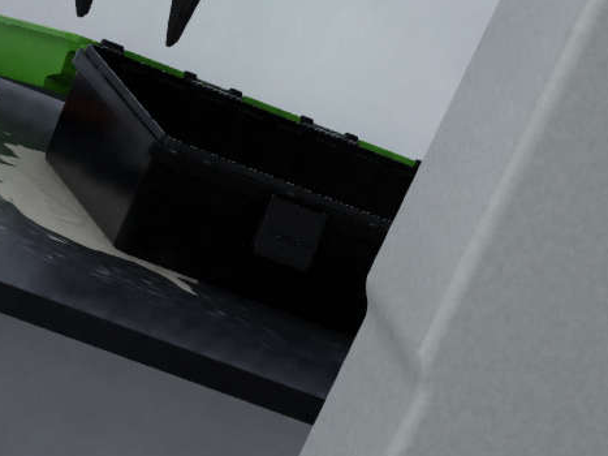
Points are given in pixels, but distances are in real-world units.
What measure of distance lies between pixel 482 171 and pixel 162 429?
80.0 cm

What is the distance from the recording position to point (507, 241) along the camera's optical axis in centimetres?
371.3

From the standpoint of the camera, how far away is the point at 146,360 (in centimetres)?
402.8

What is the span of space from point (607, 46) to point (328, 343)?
0.577 metres

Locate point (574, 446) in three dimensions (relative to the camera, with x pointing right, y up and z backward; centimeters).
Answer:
(15.0, -12.1, -375.5)

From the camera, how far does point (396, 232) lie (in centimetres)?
384.2

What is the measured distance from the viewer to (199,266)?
4.212 m

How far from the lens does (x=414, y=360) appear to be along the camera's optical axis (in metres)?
3.731

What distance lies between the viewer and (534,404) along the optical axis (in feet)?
12.283

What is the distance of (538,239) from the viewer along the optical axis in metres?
3.716

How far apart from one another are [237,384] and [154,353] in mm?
58

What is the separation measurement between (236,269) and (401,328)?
464 millimetres

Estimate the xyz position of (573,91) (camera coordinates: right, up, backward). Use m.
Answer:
(0.147, 0.074, -3.694)

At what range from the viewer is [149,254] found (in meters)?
4.199

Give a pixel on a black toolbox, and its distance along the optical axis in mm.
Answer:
[304, 197], 4212 mm
